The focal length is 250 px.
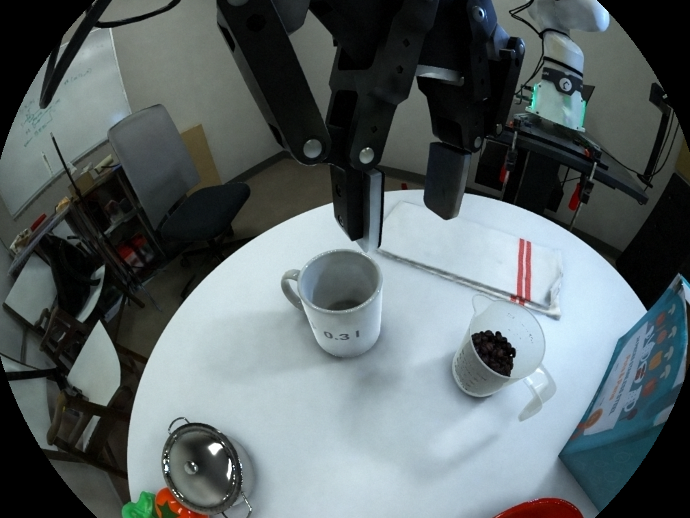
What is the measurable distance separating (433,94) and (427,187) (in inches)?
1.99

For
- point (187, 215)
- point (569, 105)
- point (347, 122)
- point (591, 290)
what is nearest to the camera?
point (347, 122)

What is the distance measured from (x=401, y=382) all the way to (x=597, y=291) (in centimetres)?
39.6

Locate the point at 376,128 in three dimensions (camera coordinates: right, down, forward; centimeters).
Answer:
(1.0, -4.1, 7.0)

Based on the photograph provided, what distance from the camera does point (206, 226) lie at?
0.98m

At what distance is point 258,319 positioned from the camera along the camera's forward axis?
32.1cm

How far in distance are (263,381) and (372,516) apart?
0.19 m

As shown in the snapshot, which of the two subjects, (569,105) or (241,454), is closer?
(241,454)

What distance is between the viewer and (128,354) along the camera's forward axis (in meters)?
0.83

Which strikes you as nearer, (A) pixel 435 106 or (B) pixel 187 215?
(A) pixel 435 106

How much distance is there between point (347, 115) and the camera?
0.08 meters

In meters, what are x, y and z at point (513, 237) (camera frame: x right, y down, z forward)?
(0.303, -0.039, 0.375)

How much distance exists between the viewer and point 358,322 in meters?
0.22

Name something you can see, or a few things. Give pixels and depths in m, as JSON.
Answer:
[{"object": "clear cup", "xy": [541, 383], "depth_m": 0.149}, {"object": "white mug", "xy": [350, 295], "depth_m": 0.314}, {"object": "silver cookware", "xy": [196, 456], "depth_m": 0.152}, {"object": "white towel", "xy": [502, 258], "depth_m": 0.344}, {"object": "chair", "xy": [92, 374], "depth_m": 0.554}]

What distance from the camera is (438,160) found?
0.361ft

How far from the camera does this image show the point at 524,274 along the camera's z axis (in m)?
0.32

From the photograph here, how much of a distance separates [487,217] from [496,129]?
40.6 centimetres

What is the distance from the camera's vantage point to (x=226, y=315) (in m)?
0.33
